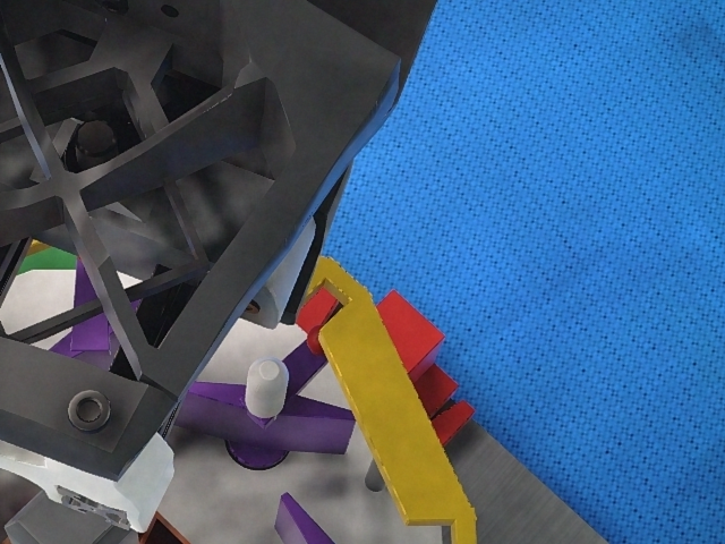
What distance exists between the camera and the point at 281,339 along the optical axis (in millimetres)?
388

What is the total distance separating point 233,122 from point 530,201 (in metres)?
0.28

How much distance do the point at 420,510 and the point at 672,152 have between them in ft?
0.67

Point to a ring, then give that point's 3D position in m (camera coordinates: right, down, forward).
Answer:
(409, 439), at (0.009, 0.032, 0.330)

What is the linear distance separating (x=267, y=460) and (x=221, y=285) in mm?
165

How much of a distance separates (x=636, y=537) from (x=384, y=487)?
10.6cm

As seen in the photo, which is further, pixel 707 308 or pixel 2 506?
pixel 707 308

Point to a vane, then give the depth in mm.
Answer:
(250, 425), 361 mm

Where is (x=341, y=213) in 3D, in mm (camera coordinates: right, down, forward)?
(-6, -16, 481)

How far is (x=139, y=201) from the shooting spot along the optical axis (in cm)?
23.7

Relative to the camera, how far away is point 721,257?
48.7 cm

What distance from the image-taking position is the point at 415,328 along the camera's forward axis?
43.2 cm

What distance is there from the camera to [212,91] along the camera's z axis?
0.784ft

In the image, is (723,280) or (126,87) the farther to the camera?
(723,280)

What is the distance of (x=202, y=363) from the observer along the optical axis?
0.714 ft

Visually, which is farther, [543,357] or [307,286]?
[543,357]

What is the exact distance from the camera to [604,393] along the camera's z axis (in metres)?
0.47

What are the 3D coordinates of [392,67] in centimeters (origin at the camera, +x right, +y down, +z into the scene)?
(0.4, -2.6, 21.9)

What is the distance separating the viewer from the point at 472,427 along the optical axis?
453mm
